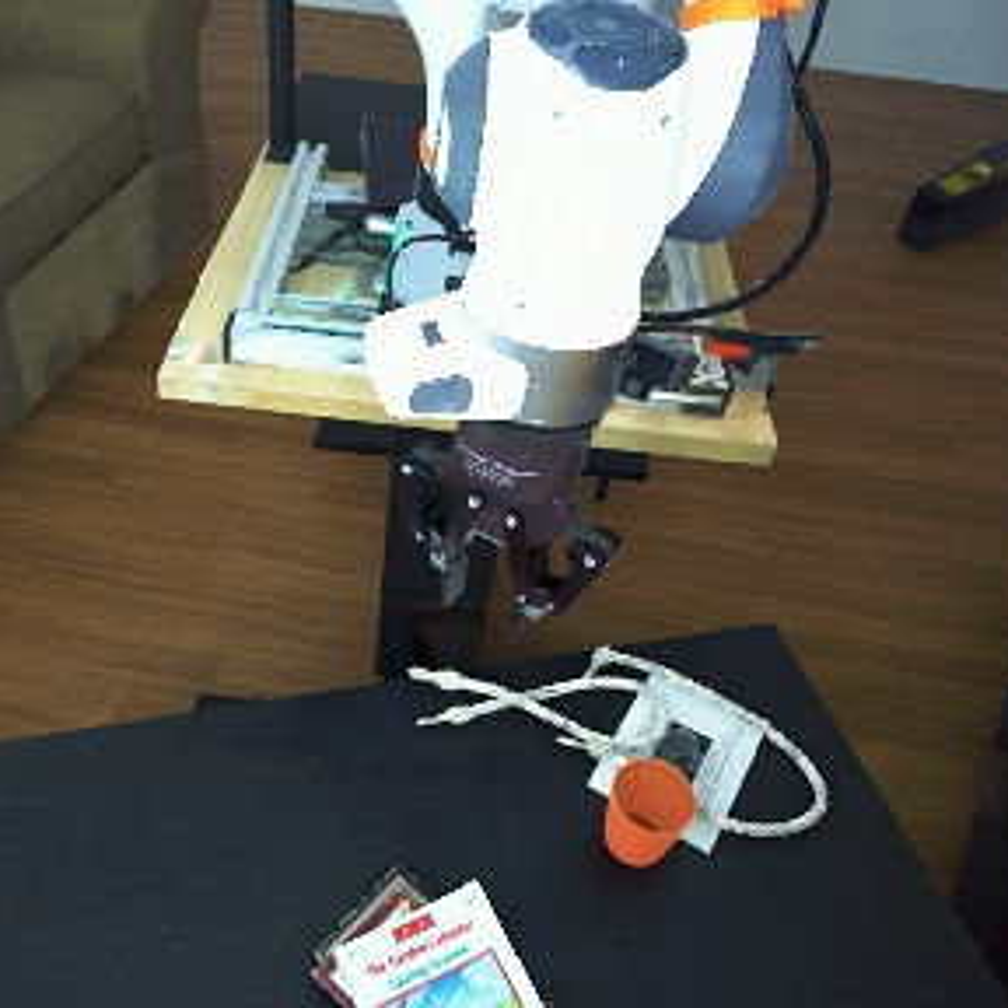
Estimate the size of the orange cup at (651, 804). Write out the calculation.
Physical size ≈ 9.2 cm
Edges: (651, 760), (651, 864)
Size in the image = 864 − 760 = 104 px
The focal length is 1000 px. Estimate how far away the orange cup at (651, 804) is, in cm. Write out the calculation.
Depth = focal length × physical size / size in the image = 1000 × 9.2 / 104 = 88.5 cm
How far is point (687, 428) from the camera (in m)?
0.98
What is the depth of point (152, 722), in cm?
102.5
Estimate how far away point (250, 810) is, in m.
0.96
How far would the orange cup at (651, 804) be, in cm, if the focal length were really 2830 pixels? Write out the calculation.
Depth = focal length × physical size / size in the image = 2830 × 9.2 / 104 = 250.3 cm
